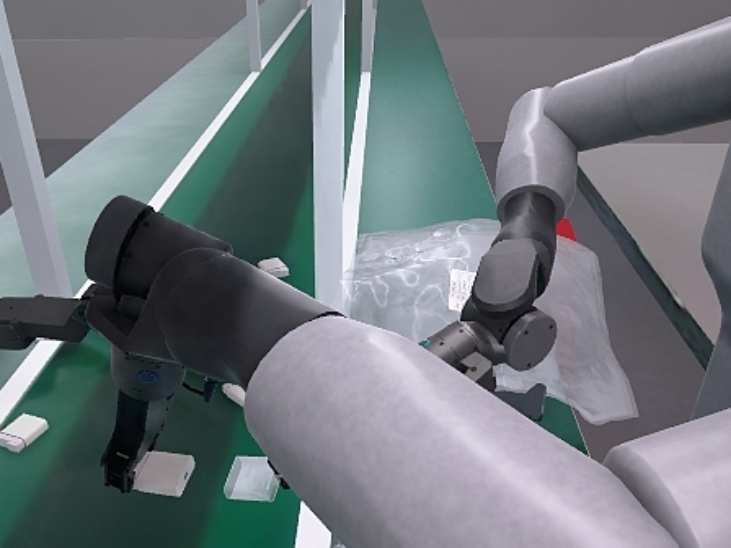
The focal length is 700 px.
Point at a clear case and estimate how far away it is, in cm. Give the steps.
Pixel: (240, 478)
Opposite edges: (251, 500), (254, 456)
Apparent span = √((254 − 251)² + (500 − 456)²) = 44 px
Real span ≈ 4.1 cm
Depth = focal length × real span ÷ apparent span = 700 × 4.1 ÷ 44 = 65.2 cm
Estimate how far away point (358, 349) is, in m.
0.286
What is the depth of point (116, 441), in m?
0.580
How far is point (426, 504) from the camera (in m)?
0.238
